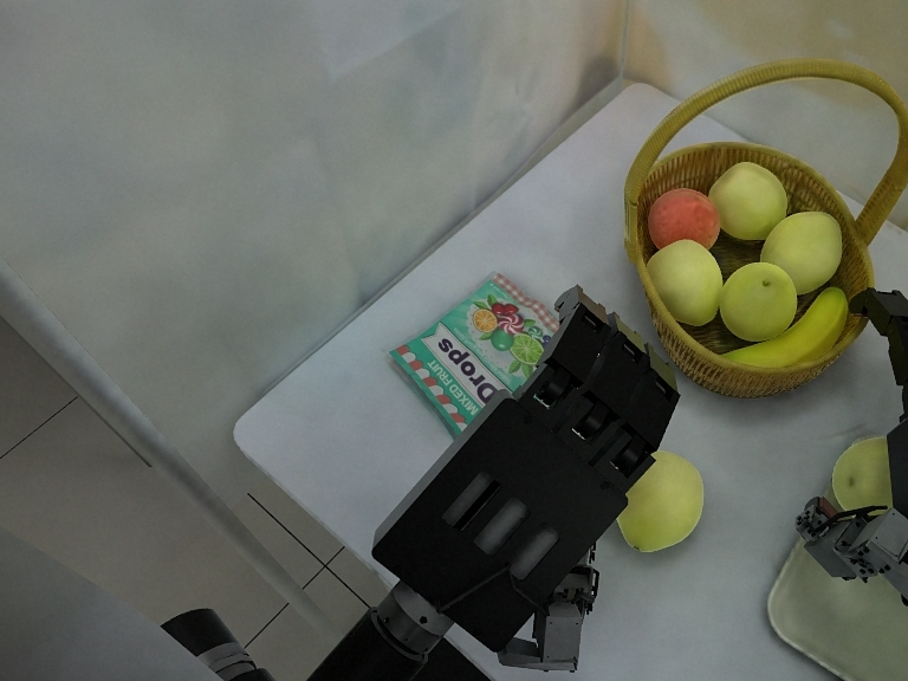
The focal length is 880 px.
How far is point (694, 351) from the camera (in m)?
0.778
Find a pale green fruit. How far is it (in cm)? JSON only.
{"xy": [806, 259], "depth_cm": 83.3}
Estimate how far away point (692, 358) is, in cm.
79.6
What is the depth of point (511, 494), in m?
0.554
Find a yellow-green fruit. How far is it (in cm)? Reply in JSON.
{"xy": [757, 318], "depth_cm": 80.6}
